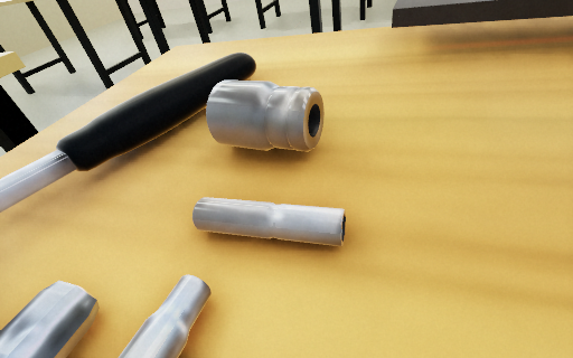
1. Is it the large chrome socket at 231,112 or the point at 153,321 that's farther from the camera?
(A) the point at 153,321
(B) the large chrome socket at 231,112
B
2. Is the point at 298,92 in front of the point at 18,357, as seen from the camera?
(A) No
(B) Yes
A
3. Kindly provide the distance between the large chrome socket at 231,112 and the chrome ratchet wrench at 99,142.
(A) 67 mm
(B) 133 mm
A
